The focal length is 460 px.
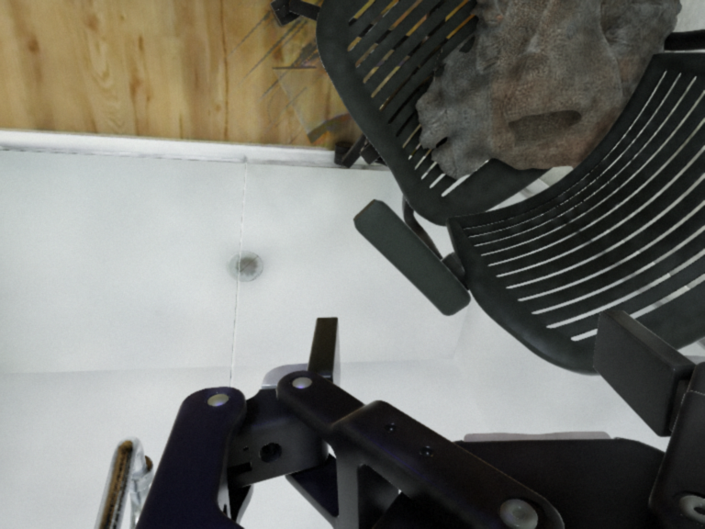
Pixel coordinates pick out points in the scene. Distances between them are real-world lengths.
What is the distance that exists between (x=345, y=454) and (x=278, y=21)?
117.5 cm

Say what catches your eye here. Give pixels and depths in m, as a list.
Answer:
- black chair (419, 270): 0.653 m
- grey towel (456, 165): 0.823 m

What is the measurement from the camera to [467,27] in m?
0.717

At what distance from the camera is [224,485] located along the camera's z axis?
0.280 feet

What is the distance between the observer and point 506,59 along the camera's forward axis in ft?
2.305

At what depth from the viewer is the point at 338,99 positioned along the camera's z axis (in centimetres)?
119.9

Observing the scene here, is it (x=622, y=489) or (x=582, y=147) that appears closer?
(x=622, y=489)

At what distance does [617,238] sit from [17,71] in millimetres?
1260

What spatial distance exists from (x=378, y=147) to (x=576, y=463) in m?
0.721

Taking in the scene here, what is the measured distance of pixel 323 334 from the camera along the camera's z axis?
0.459ft

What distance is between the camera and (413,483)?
0.076 m

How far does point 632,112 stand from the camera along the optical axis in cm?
73.0

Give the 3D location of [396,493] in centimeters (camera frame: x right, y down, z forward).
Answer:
(0.9, 4.9, 10.0)

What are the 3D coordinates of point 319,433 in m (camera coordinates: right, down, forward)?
(-0.007, 0.035, 0.097)

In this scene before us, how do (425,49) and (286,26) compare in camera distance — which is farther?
(286,26)

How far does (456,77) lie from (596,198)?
291 millimetres

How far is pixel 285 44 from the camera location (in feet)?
3.645

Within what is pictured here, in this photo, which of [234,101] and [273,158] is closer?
[234,101]
